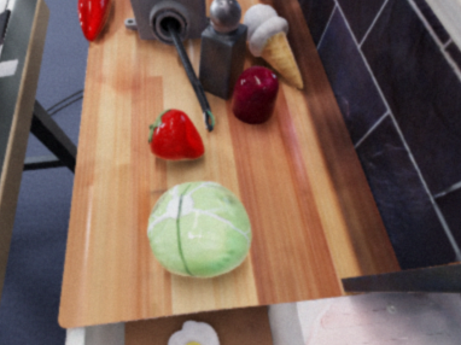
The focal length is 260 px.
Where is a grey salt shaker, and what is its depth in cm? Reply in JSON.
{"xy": [216, 58], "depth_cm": 21.3}
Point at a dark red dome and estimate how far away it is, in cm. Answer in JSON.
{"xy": [261, 94], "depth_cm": 20.7}
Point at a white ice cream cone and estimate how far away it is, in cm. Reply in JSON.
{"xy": [278, 50], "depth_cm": 24.1}
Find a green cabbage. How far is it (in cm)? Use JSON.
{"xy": [205, 211], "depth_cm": 13.5}
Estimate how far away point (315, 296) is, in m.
0.179
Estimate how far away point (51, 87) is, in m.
0.943
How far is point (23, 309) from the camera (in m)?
0.653
